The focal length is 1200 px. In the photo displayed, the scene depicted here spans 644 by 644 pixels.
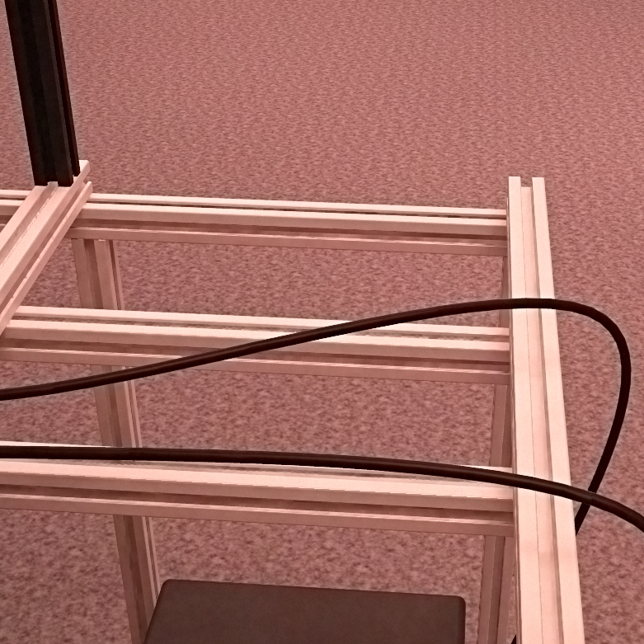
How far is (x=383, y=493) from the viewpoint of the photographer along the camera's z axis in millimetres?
464

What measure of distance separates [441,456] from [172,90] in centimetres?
133.3

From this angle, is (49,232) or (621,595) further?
(621,595)

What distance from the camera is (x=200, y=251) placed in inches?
76.21

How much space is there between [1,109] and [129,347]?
201.4cm

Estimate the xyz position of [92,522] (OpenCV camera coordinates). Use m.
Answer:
(-0.263, 0.230, 1.389)

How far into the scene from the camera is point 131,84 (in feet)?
8.439

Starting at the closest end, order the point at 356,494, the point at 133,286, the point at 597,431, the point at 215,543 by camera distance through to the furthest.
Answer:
the point at 356,494
the point at 215,543
the point at 597,431
the point at 133,286

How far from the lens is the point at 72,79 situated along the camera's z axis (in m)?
2.602

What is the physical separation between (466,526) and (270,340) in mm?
111

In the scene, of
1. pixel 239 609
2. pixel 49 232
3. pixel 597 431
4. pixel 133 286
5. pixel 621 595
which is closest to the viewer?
pixel 49 232

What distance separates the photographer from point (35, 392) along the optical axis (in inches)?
16.72

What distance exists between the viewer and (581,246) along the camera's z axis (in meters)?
1.929

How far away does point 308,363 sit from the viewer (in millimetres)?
565

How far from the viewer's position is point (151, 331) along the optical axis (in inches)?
22.33

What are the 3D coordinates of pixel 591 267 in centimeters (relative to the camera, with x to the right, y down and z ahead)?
(42.5, -8.6, 186.8)

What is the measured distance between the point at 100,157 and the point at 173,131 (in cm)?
17.0

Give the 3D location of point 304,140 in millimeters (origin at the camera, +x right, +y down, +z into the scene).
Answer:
(-33, -349, 2308)

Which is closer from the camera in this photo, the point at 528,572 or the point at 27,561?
the point at 528,572

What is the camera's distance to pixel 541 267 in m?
0.571

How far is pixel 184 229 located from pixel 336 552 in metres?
0.728

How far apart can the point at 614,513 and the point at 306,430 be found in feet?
3.823
